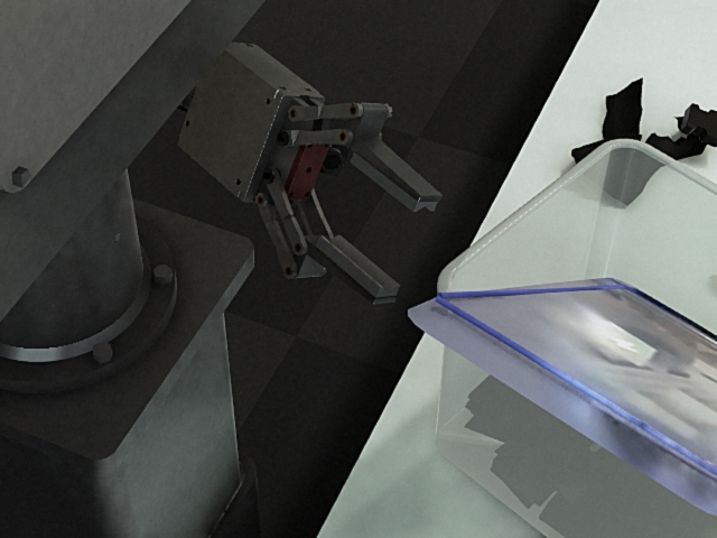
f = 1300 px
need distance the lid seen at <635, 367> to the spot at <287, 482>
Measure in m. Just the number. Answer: 1.06
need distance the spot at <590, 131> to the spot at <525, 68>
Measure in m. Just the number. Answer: 1.26
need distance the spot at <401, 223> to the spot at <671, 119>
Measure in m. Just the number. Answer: 0.97
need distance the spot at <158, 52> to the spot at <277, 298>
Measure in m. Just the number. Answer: 1.48
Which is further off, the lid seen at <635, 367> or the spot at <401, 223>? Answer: spot at <401, 223>
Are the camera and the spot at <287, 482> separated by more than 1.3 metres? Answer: yes
